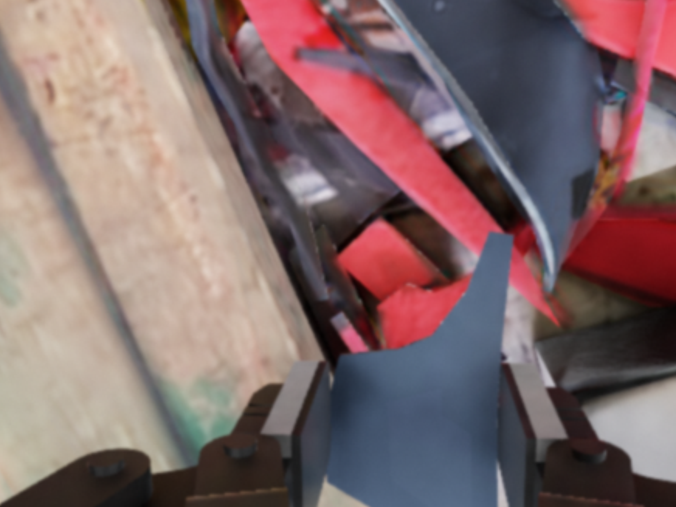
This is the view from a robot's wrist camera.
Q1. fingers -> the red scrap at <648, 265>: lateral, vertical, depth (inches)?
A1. 2.6 in to the right, 0.7 in up and 2.6 in forward.

